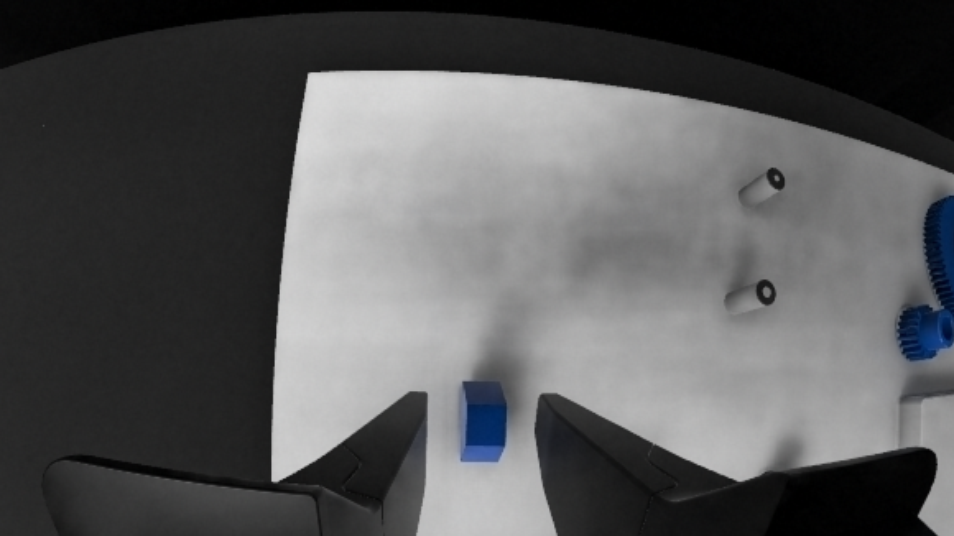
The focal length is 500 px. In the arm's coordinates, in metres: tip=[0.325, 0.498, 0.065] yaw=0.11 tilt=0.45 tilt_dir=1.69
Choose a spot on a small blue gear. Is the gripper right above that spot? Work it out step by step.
Small blue gear: pixel (915, 336)
Going straight down, the gripper lands at: (480, 415)
Offset right in the picture: about 0.174 m
Offset up in the picture: about 0.022 m
Picture right, in the arm's axes = (cos(yaw), sin(yaw)) = (cos(0.11), sin(0.11)) = (0.994, 0.110)
Picture up, in the arm's axes = (-sin(yaw), cos(yaw)) = (-0.110, 0.994)
Move = offset right * picture right + offset up * picture up = 0.174 * (0.994, 0.110) + 0.022 * (-0.110, 0.994) = (0.171, 0.041) m
New position = tip + move = (0.325, 0.498) + (0.171, 0.041) = (0.496, 0.539) m
Length of the move = sqrt(0.171^2 + 0.041^2) = 0.176 m
Lined up (within 0.02 m)? 0.176 >= 0.02, so no
